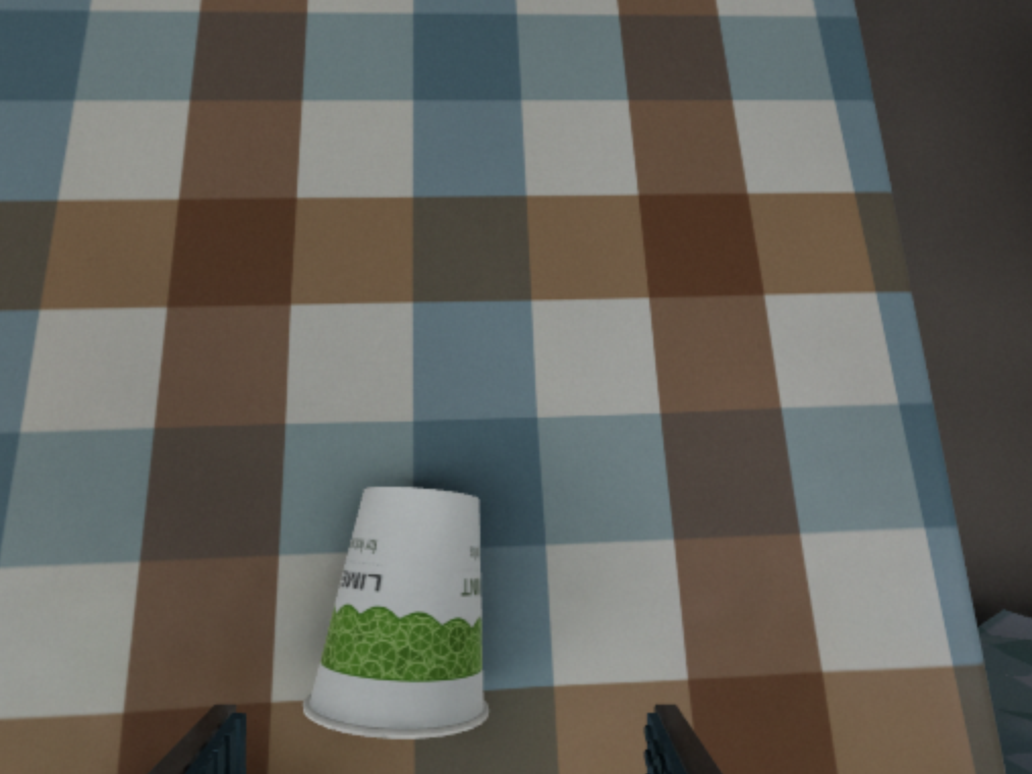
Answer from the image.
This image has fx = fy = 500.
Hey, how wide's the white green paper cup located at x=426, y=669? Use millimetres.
58
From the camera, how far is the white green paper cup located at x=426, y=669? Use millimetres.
177
